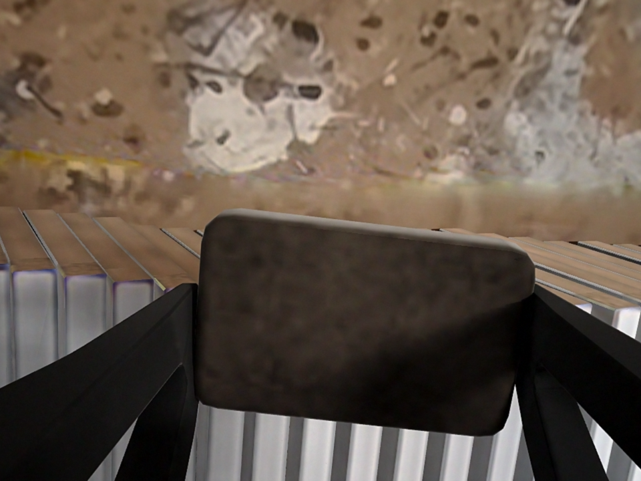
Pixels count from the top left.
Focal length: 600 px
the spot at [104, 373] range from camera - 7 cm
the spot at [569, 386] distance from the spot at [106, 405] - 6 cm
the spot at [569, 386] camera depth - 8 cm
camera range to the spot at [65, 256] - 22 cm
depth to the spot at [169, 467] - 9 cm
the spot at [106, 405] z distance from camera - 7 cm
